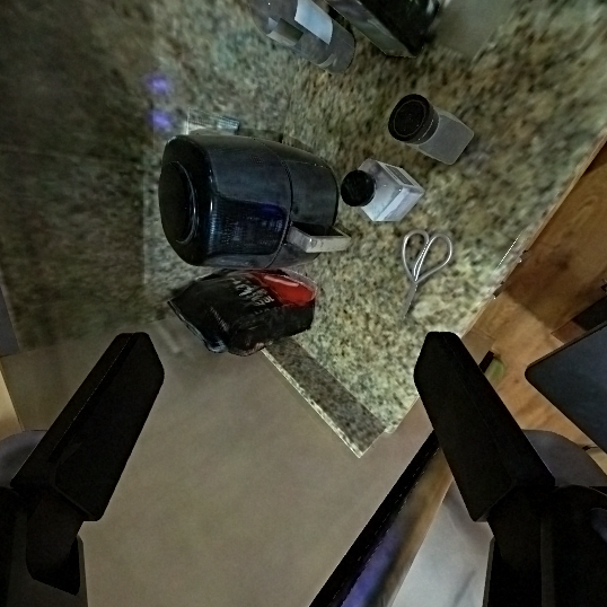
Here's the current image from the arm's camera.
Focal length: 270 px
Find the distance between the clear bottle at (278, 1) and the camera. Answer: 0.387 m
Estimate, in the real 3D scene, the distance from the black air fryer at (262, 201) to the clear bottle at (278, 1). Answer: 0.297 m
Can you tell if the black air fryer at (262, 201) is more than 0.24 m away from the camera? True or false? Answer: true
Guess how far the black bag at (229, 302) is from the lens. Answer: 0.659 m
Estimate how far from the lens the surface at (590, 58) is. Answer: 0.330 m
